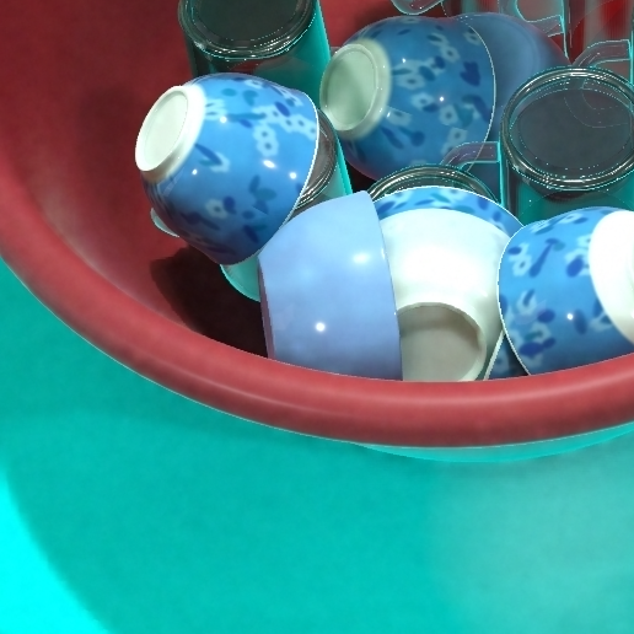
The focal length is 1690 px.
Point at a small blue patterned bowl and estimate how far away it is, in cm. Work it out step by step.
Position in the image: (225, 148)
Opposite edges: (182, 239), (262, 78)
Size in the image = sqrt((262 - 182)**2 + (239 - 78)**2) = 180 px
Real size ~ 7.3 cm
Distance = focal length * real size / size in the image = 1690 * 7.3 / 180 = 68.5 cm
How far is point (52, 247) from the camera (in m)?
0.59
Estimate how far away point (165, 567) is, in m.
0.69
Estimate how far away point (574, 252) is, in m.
0.62
